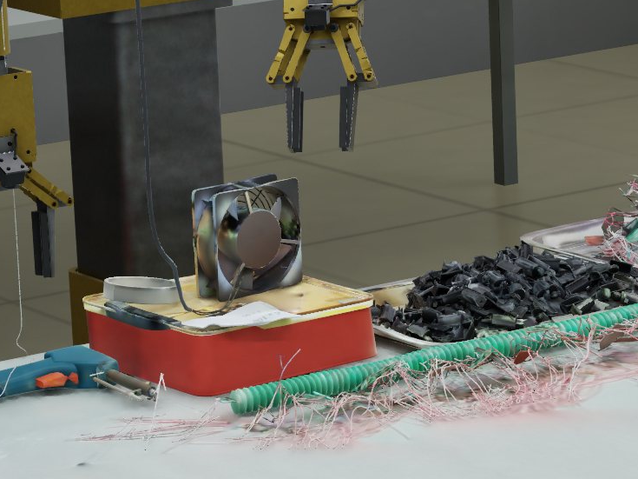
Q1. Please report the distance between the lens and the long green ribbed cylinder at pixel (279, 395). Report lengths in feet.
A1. 12 feet.

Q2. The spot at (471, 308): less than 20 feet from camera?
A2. Yep.

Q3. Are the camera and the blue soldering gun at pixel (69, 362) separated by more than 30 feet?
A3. Nope.

